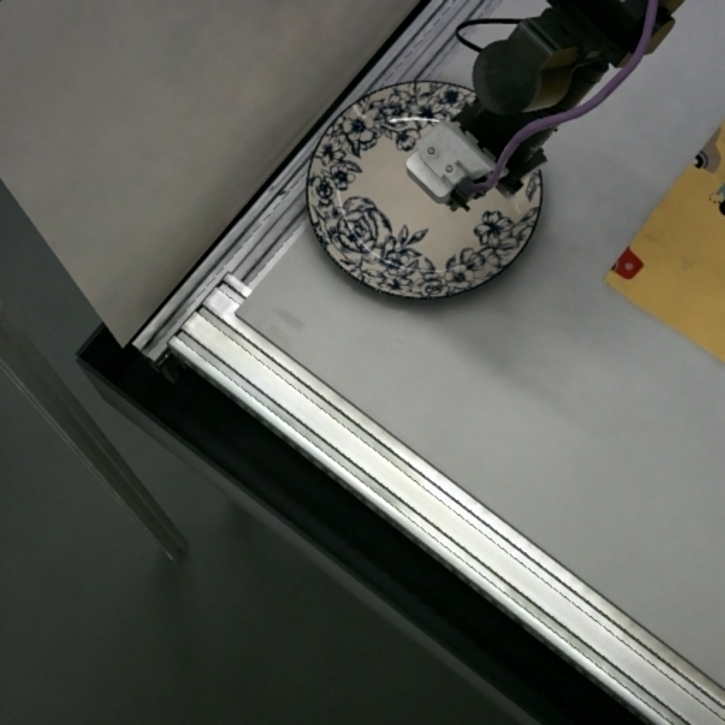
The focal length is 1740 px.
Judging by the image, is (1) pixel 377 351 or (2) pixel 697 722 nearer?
(2) pixel 697 722

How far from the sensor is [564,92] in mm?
1335

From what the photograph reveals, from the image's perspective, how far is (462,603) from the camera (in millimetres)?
1655

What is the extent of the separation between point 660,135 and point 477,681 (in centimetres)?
53.3

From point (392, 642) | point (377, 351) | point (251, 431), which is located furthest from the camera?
point (392, 642)

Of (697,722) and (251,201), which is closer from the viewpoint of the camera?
(697,722)

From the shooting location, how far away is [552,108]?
1.372m

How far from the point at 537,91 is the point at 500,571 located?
45.1 centimetres

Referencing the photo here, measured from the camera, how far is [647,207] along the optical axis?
1.602 metres

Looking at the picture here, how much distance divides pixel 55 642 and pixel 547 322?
99.1 cm

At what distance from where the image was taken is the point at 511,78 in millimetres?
1298

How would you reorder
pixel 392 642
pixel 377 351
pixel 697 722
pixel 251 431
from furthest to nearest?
1. pixel 392 642
2. pixel 251 431
3. pixel 377 351
4. pixel 697 722

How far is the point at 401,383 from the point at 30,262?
1.015m

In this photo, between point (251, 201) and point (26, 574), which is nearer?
point (251, 201)

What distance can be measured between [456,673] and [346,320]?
0.345 m

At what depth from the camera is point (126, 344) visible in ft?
5.561

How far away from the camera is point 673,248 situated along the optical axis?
1588 mm

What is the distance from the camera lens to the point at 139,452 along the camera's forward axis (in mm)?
2347

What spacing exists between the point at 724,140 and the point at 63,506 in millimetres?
1103

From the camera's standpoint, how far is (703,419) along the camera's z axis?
1.542 metres

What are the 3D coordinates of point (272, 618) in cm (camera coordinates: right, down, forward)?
(-11.8, 33.5, 227.3)

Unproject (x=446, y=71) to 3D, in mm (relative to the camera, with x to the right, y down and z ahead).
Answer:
(80, -277, 1652)

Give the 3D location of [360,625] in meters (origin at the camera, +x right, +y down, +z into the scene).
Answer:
(-0.003, 0.343, 2.264)
